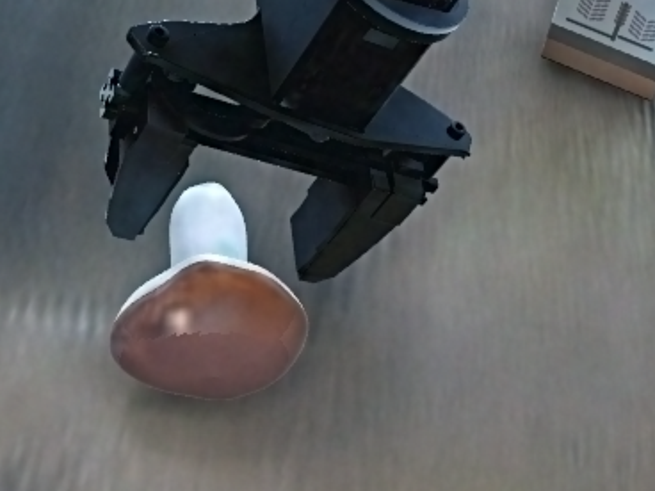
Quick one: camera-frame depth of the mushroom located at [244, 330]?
Around 34 cm.
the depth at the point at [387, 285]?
Around 40 cm.
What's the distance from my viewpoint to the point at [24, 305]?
Around 38 cm.
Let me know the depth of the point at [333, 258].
Around 37 cm.
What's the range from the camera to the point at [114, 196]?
Around 34 cm.
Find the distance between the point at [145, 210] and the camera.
Around 35 cm.
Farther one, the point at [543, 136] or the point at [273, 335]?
The point at [543, 136].
